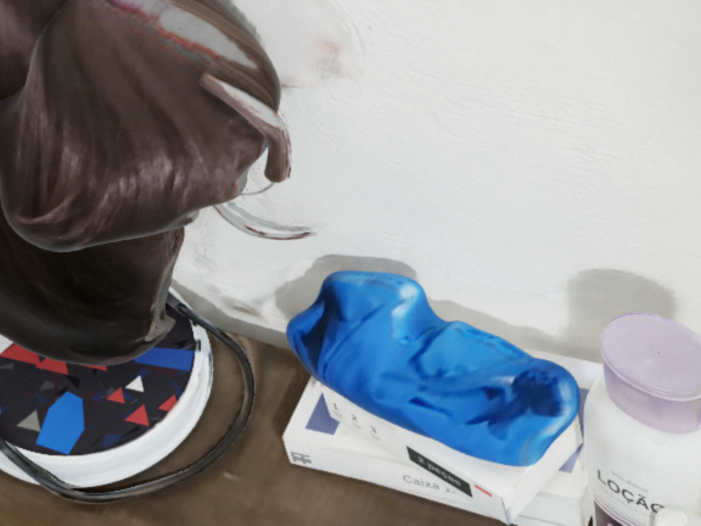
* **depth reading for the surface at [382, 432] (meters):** 1.42
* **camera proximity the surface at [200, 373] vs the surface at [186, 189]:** surface at [186, 189]
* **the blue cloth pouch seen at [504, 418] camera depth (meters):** 1.36
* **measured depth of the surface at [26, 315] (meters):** 1.41
